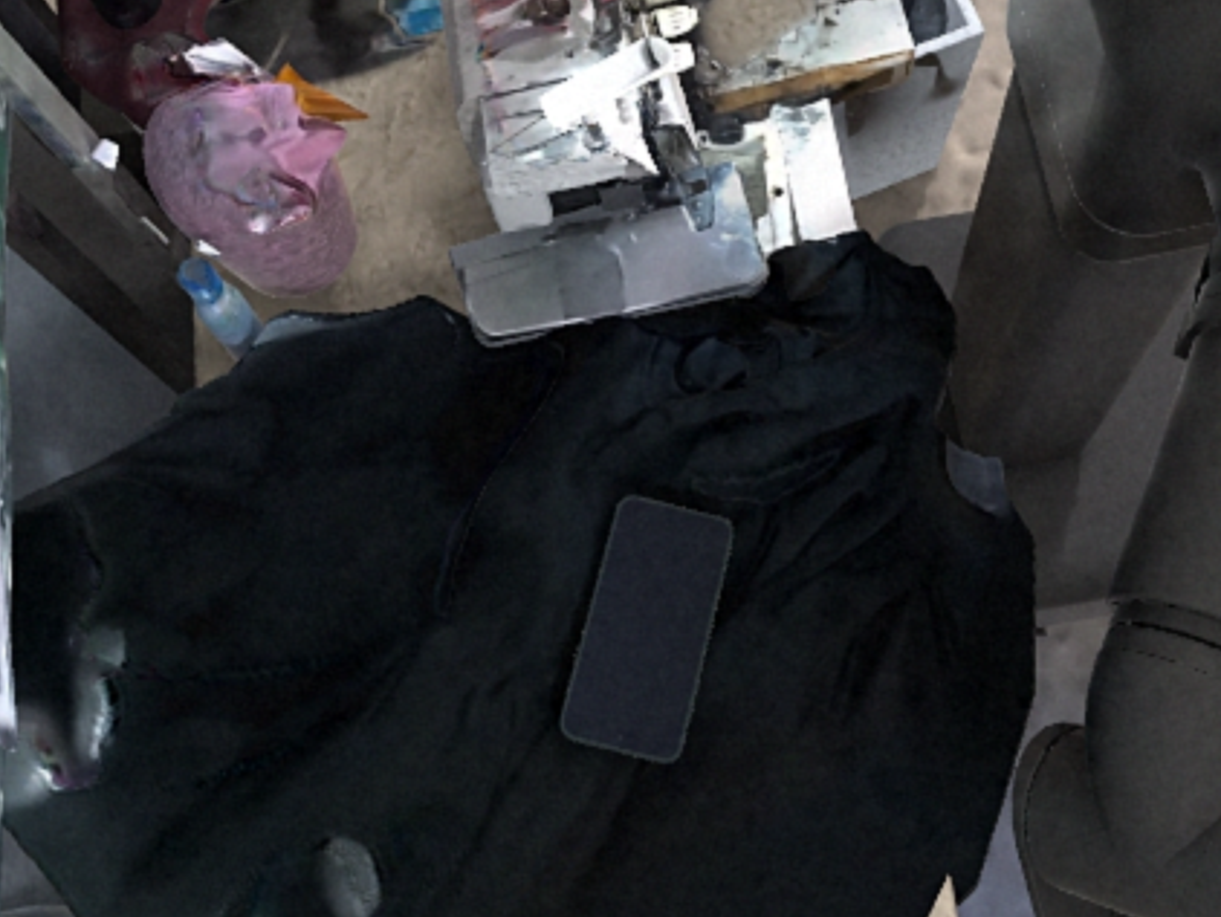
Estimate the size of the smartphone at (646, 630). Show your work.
True size ≈ 15.9 cm
Opposite edges: (617, 751), (678, 506)
Size in pixels = √((678 - 617)² + (751 - 506)²) = 252 px
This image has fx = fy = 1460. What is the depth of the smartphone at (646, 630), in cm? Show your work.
Depth = focal length · true size / size in pixels = 1460 · 15.9 / 252 = 92.1 cm
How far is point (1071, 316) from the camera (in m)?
1.179
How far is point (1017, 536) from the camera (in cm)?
106.5
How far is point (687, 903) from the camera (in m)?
0.901
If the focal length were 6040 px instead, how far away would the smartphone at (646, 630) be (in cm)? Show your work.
Depth = focal length · true size / size in pixels = 6040 · 15.9 / 252 = 381.1 cm
